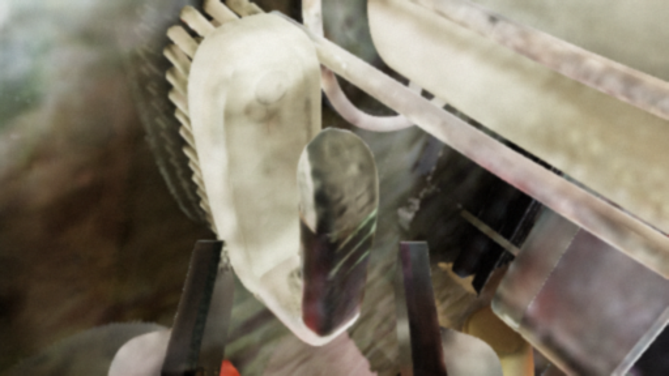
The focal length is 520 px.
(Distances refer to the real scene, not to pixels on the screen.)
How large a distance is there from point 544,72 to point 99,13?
0.109m

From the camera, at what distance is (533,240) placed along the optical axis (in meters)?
0.293

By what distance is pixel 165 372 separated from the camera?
104 millimetres

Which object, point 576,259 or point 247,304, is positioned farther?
point 576,259

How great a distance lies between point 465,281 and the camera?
1.357 ft

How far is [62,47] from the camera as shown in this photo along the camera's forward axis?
4.85 inches

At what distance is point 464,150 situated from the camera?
0.108 meters

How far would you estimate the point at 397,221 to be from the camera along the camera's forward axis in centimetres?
28.2

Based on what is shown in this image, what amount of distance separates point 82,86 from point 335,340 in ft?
0.750

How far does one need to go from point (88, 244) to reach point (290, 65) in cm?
8.6

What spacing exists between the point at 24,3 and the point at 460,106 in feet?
0.398

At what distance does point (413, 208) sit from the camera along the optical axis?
11.23 inches

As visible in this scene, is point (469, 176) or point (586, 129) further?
point (469, 176)

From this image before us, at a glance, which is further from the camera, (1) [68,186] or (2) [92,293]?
(2) [92,293]

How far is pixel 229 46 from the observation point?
0.118 m

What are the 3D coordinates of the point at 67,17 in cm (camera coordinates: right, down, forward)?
(-6.2, -4.0, 12.0)

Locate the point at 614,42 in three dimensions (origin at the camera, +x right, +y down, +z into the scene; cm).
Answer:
(6.2, -3.2, 11.4)
